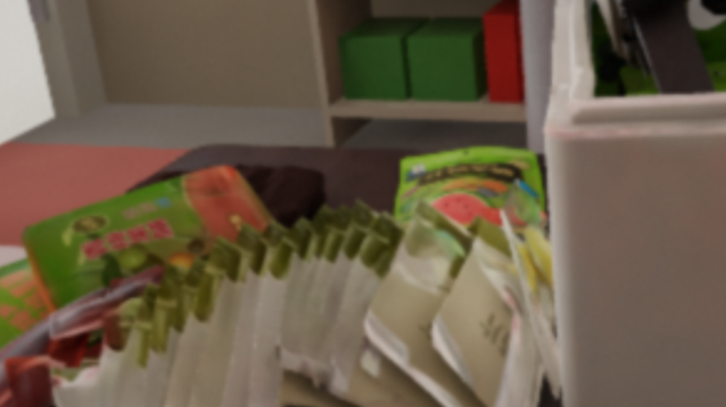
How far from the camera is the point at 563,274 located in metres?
0.520

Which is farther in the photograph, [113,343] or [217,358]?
[113,343]

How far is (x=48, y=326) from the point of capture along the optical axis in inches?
26.19

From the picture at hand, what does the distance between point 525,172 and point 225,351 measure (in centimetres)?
38.9

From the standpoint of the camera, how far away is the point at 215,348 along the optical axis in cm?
56.3

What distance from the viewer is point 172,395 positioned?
55.6 centimetres

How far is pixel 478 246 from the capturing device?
2.008 feet

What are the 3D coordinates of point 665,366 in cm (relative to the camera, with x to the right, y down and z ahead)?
(14.2, 7.7, 52.8)

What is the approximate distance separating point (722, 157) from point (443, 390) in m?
0.174

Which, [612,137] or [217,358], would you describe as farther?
[217,358]

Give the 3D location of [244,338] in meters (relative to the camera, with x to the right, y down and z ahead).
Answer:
(-0.058, 0.067, 0.571)

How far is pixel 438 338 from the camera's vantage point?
547mm

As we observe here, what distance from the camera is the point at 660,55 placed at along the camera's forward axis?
22.95 inches

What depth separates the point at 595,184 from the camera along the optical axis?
1.631 ft

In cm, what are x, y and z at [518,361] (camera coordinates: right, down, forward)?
(8.0, 8.1, 58.3)

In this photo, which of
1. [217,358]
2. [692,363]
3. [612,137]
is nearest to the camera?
[612,137]

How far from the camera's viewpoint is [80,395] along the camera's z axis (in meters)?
0.592

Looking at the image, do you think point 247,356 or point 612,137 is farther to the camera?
point 247,356

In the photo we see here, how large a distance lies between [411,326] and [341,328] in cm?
3.4

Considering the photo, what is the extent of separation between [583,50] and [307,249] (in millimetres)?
186

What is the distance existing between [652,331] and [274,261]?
0.213 metres

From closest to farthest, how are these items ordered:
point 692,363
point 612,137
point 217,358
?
point 612,137, point 692,363, point 217,358
